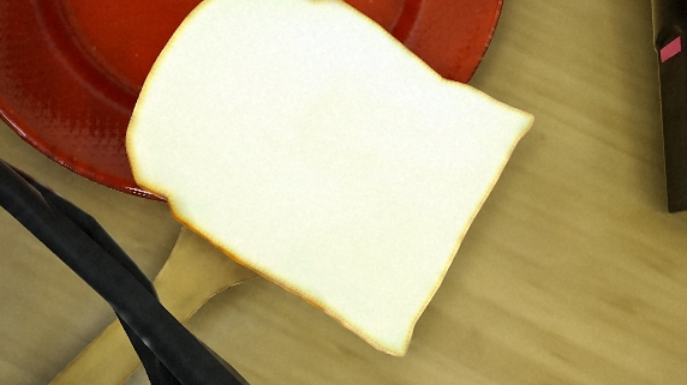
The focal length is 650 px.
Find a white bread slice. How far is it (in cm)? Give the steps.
Location: (318, 91)
Endpoints: (159, 54), (464, 237)
Apparent span = sqrt((464 - 159)^2 + (237 - 54)^2) = 356 px
True span: about 13.1 cm
Distance = focal length * true span / apparent span = 650 * 13.1 / 356 = 23.9 cm
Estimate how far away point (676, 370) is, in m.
0.276
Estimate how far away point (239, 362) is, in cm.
26.7
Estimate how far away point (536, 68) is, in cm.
31.0
